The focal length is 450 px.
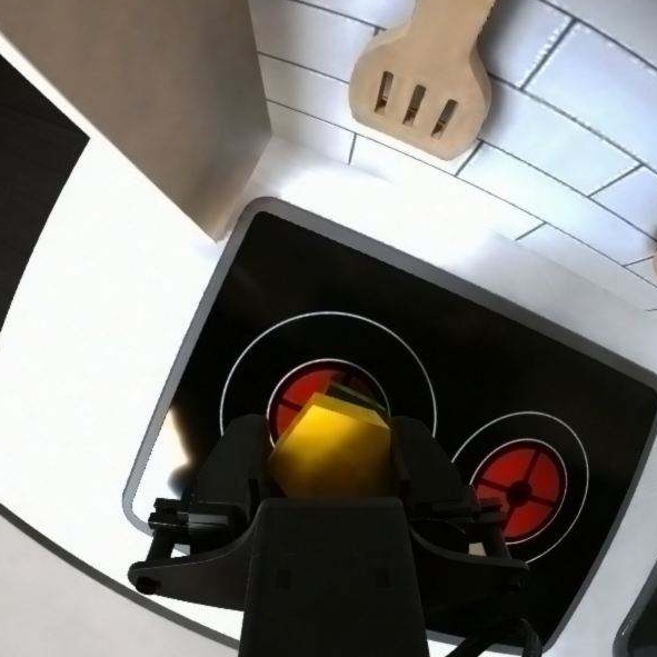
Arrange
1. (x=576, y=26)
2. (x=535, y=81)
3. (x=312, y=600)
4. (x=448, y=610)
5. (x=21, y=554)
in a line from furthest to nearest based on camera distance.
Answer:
(x=21, y=554), (x=448, y=610), (x=535, y=81), (x=576, y=26), (x=312, y=600)

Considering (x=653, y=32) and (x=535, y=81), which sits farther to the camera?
(x=535, y=81)

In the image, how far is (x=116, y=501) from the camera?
0.218m

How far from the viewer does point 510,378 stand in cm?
22.2

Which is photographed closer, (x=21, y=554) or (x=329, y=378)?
(x=329, y=378)

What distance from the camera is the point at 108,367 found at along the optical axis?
8.73 inches

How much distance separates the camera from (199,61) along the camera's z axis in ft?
0.391

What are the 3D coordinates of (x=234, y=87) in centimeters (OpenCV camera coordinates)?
(-3.6, -9.2, 15.3)

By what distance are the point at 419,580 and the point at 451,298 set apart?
0.510 ft

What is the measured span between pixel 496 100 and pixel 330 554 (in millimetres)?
138

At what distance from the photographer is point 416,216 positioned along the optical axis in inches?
9.01

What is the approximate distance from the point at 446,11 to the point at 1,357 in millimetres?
278

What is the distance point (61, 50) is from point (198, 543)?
118mm

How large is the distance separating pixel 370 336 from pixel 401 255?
1.73 inches

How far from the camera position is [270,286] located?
222mm

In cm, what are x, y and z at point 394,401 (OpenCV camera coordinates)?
(3.2, 3.7, 22.0)

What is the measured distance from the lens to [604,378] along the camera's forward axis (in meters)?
0.223

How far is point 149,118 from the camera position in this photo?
0.111 m

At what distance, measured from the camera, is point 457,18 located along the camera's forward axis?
0.251 feet

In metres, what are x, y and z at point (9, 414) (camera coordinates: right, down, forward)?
(-0.189, 0.055, 0.219)

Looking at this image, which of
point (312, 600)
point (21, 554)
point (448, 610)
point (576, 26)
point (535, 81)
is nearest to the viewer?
point (312, 600)

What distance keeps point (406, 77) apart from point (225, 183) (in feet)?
0.374

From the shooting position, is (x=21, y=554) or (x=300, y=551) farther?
(x=21, y=554)
